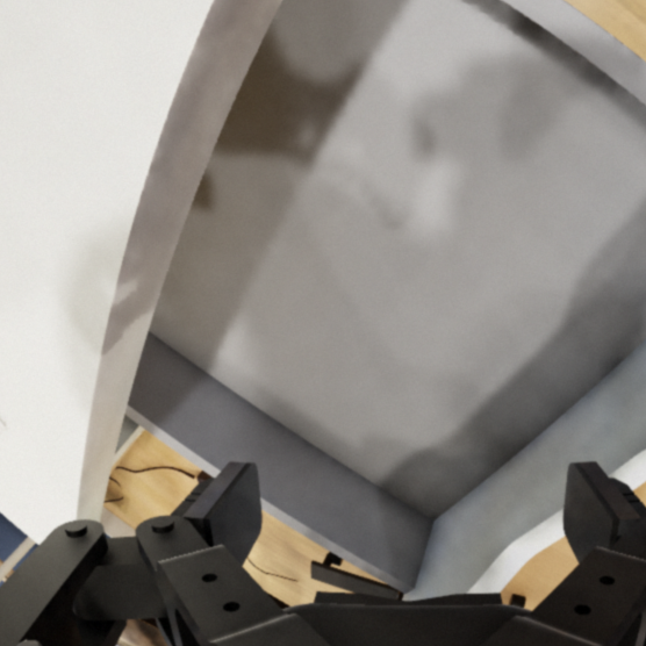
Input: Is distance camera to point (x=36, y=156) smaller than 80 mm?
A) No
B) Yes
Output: A) No
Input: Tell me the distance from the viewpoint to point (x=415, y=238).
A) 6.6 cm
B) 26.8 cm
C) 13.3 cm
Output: B) 26.8 cm
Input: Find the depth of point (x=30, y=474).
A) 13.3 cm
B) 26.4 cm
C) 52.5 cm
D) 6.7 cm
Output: B) 26.4 cm
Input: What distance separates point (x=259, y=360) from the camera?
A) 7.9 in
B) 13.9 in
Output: B) 13.9 in
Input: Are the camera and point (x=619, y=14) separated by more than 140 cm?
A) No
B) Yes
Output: A) No
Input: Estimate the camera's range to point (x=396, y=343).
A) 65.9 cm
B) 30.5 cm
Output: B) 30.5 cm
